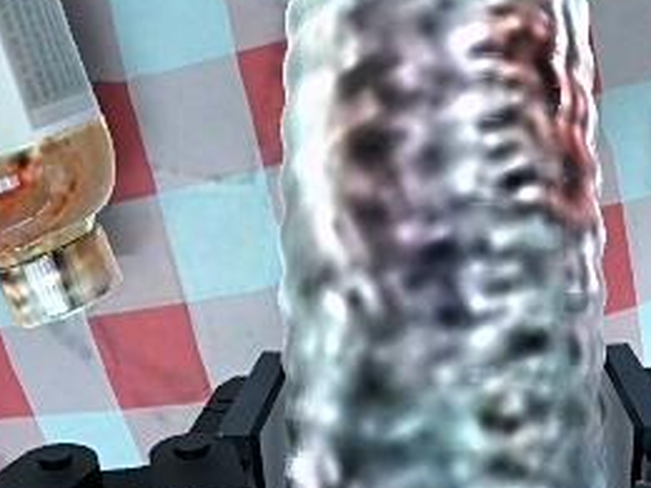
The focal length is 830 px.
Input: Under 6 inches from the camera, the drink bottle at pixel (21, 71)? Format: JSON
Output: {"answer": false}
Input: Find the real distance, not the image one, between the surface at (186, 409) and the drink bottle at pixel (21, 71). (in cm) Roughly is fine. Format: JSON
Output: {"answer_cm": 14}
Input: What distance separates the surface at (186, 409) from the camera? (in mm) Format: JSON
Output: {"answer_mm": 305}
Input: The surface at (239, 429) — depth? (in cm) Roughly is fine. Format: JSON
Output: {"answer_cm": 12}
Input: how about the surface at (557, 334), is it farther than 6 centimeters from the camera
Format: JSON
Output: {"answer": true}
